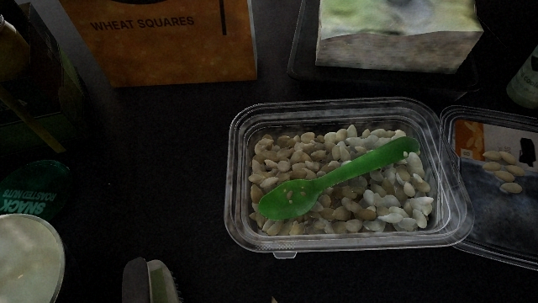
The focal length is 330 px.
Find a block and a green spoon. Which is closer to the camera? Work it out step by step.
Block: pixel (398, 67), depth ≈ 37.9 cm
Green spoon: pixel (367, 162), depth ≈ 29.1 cm
Comparison: 29.1 < 37.9
Answer: green spoon
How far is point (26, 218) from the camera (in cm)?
26.3
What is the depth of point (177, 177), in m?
0.355
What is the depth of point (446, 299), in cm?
27.4
